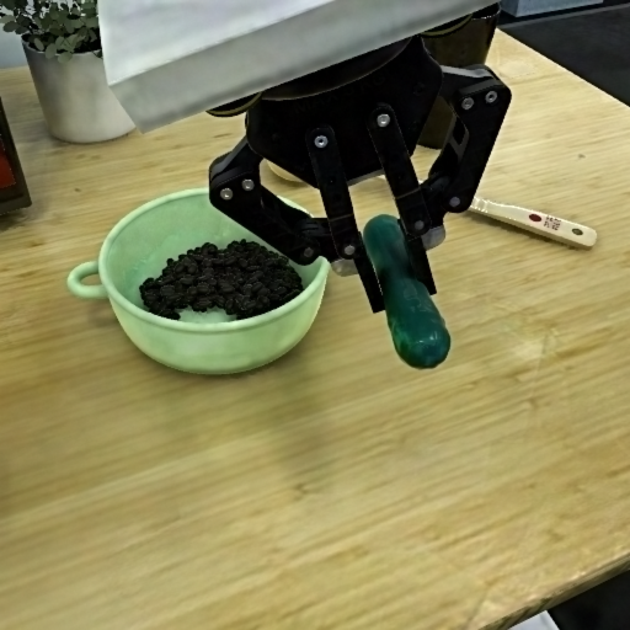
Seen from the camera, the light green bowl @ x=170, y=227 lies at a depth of 52.1 cm.
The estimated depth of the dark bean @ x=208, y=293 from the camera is 48.9 cm.
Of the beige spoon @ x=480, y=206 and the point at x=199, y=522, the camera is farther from the beige spoon @ x=480, y=206.
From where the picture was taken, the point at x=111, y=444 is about 41.0 cm away.
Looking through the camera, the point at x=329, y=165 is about 28.4 cm away.
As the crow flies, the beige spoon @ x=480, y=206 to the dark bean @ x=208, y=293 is 24.7 cm.
